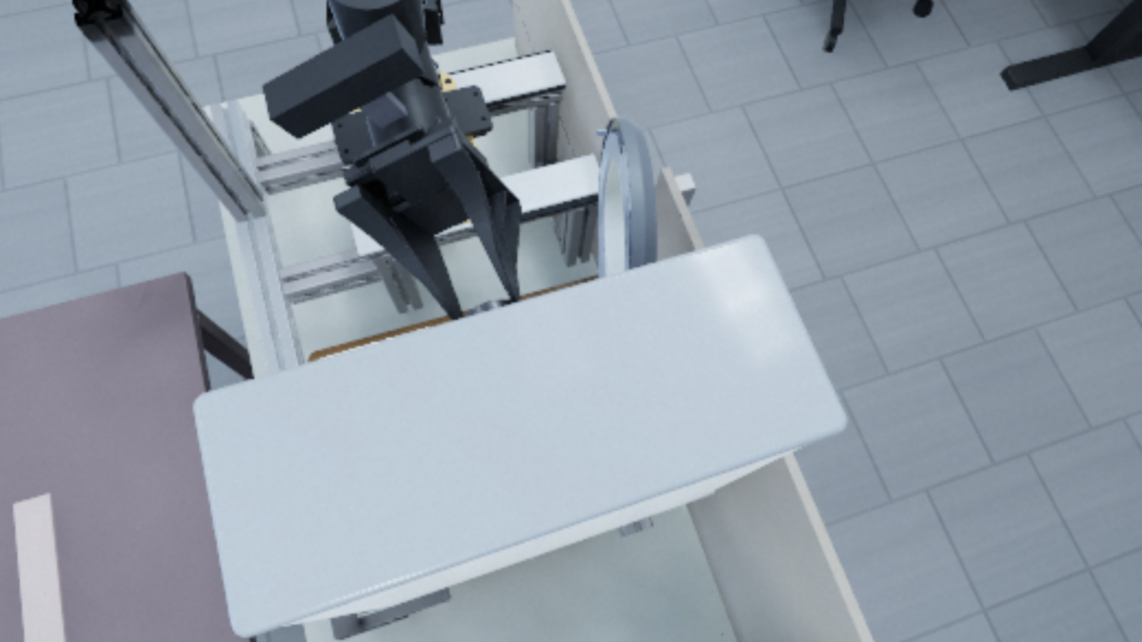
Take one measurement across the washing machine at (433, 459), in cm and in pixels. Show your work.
Actual size ≈ 37.5 cm
Edge pixels: (212, 524), (815, 349)
Apparent size = √((815 - 212)² + (524 - 349)²) = 628 px
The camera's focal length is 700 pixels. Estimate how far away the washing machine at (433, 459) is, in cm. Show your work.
Distance from the camera = focal length × actual size / apparent size = 700 × 37.5 / 628 = 41.8 cm
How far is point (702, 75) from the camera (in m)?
2.17
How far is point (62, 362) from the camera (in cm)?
103.1
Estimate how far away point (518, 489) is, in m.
0.41
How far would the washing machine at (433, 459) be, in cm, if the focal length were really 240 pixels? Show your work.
Distance from the camera = focal length × actual size / apparent size = 240 × 37.5 / 628 = 14.3 cm
